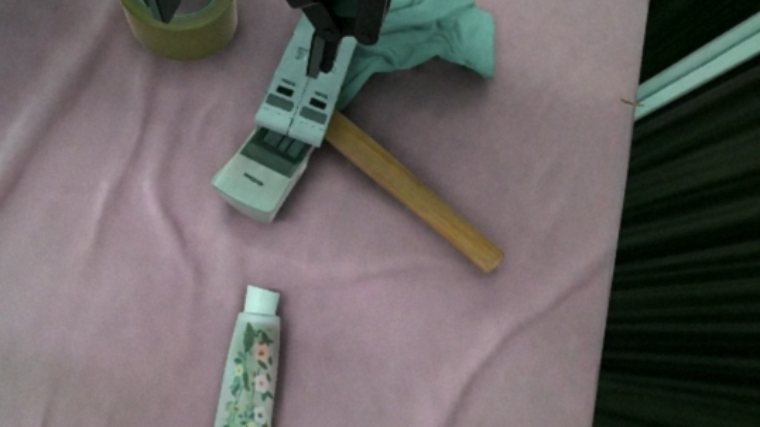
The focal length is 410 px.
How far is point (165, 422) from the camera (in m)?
0.324
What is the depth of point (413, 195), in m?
0.389
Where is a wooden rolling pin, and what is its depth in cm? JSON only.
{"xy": [425, 209], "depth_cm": 38.9}
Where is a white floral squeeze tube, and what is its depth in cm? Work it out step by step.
Pixel: (242, 369)
Opposite edges: (221, 383), (275, 389)
Apparent span = √((275 - 221)² + (389 - 383)²) = 54 px
Real span ≈ 4.2 cm
Depth = focal length · real span / apparent span = 410 · 4.2 / 54 = 31.9 cm
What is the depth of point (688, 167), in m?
0.674
